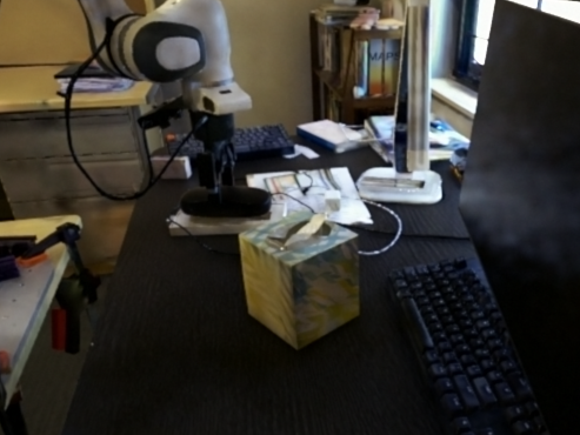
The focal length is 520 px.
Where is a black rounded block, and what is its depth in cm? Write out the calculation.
Pixel: (232, 206)
Opposite edges: (180, 201), (271, 201)
Size in the image = 271 - 180 = 91 px
True size ~ 16.8 cm
Distance from the camera = focal length * true size / size in the image = 520 * 16.8 / 91 = 96.0 cm
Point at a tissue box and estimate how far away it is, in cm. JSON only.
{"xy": [292, 256], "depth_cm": 62.7}
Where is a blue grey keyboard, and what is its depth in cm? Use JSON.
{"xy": [253, 142], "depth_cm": 131.5}
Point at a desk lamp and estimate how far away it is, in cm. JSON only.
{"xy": [411, 107], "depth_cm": 99.5}
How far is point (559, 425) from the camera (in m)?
0.421
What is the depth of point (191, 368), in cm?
64.2
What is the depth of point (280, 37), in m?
2.591
